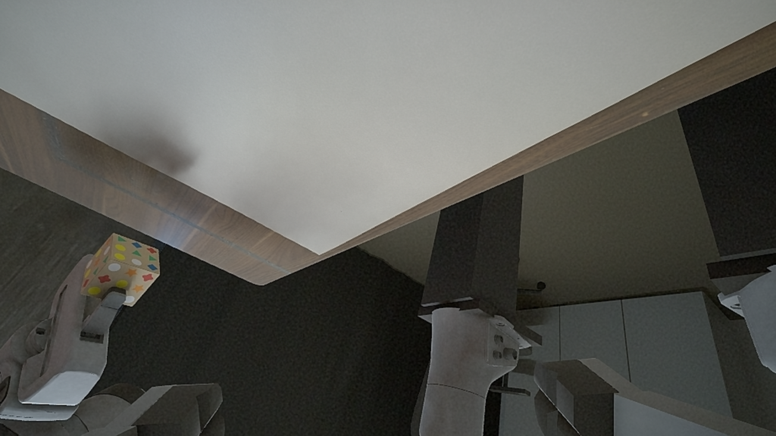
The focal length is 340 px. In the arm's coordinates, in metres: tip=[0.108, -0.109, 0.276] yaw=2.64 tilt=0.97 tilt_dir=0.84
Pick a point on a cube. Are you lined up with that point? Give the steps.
Cube: at (140, 260)
Going straight down, the gripper lands: above the image
Error right in the image ~ -0.327 m
Error up in the image ~ -0.276 m
Image right, in the arm's axes = (cos(yaw), sin(yaw)) = (cos(2.64), sin(2.64)) = (-0.877, 0.481)
Image up, in the arm's axes = (-sin(yaw), cos(yaw)) = (-0.481, -0.877)
Move = error right * image right + error up * image up = -0.327 * (-0.877, 0.481) + (-0.276) * (-0.481, -0.877) = (0.420, 0.085) m
New position = tip + move = (0.108, -0.109) + (0.420, 0.085) = (0.528, -0.024) m
Distance to move = sqrt(0.420**2 + 0.085**2) = 0.429 m
Lined up (within 0.02 m)? 0.429 >= 0.02, so no
